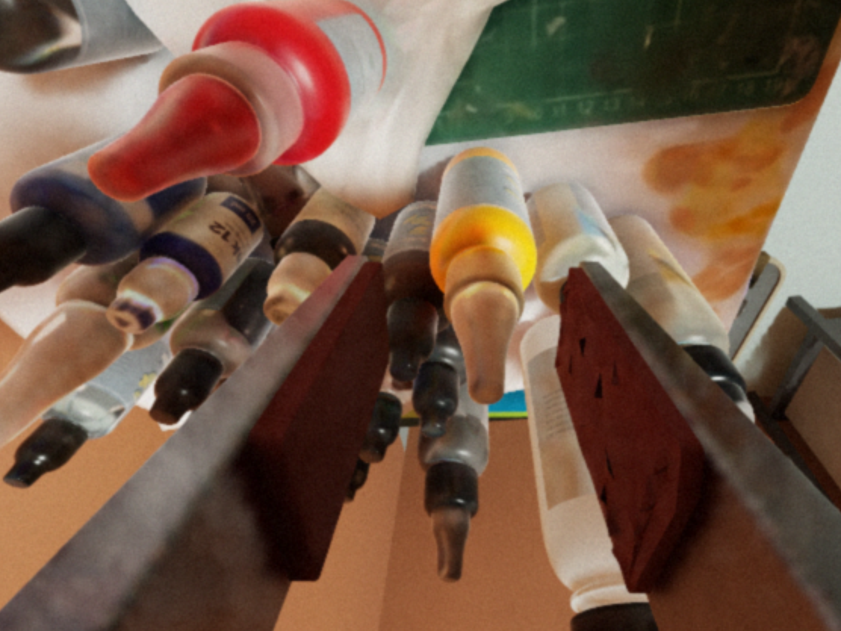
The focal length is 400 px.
**Question:** Please give the three-axis offset from the jaws to the red paint bottle at (319, 52).
(A) 3.4 cm to the right / 4.6 cm up / 3.7 cm forward
(B) 3.4 cm to the left / 4.6 cm down / 3.7 cm forward
(C) 3.4 cm to the right / 4.6 cm down / 3.7 cm forward
(D) 3.4 cm to the left / 4.6 cm up / 3.7 cm forward
**Answer:** (D)

**Question:** Under 7 cm from my fingertips to the surface at (62, 186)?
(A) Yes
(B) No
**Answer:** (B)

**Question:** What lateral and vertical jog brings the TCP onto the line toward the surface at (177, 17)?
(A) 9.4 cm to the right / 6.1 cm down
(B) 9.4 cm to the left / 6.1 cm up
(C) 9.4 cm to the right / 6.1 cm up
(D) 9.4 cm to the left / 6.1 cm down
**Answer:** (B)

**Question:** Range to the surface at (177, 17)?
(A) 6.5 cm
(B) 24.5 cm
(C) 12.6 cm
**Answer:** (C)

